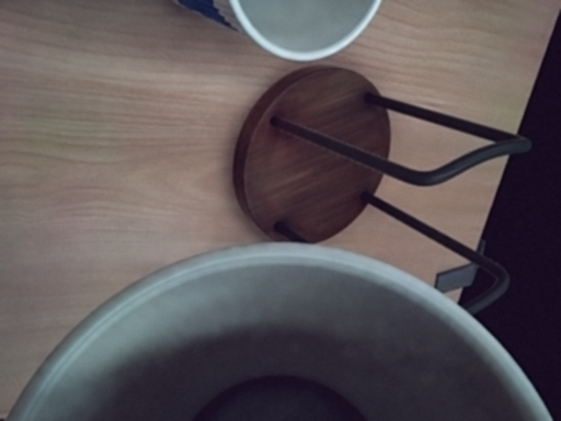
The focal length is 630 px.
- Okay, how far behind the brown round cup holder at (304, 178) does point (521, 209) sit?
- 106.2 centimeters.
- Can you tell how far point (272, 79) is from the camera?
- 34.0 centimeters.
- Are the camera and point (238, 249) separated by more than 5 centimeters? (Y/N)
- Y.
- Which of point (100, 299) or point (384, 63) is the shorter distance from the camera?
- Point (100, 299).
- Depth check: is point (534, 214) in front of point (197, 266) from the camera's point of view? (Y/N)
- N.
